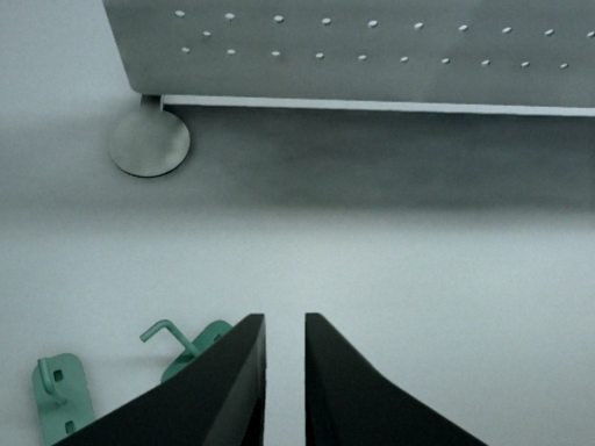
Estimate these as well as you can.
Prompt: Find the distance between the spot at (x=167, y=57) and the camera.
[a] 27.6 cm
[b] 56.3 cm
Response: [a] 27.6 cm

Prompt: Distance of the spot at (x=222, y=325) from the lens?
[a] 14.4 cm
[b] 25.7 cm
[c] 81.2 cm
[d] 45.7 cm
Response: [b] 25.7 cm

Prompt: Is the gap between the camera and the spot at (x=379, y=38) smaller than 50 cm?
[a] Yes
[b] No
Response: [a] Yes

